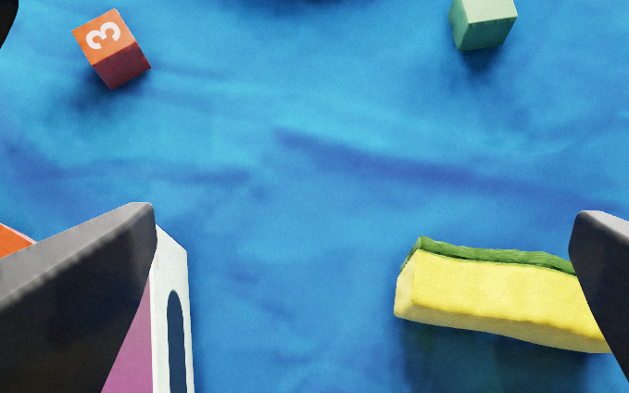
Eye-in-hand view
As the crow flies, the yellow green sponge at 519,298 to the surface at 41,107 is 12 inches.
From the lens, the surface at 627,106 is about 13 inches away.
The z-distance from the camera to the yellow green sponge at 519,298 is 8 inches.
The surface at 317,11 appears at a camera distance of 14 inches.
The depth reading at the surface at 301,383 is 11 inches.
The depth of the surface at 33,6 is 14 inches.
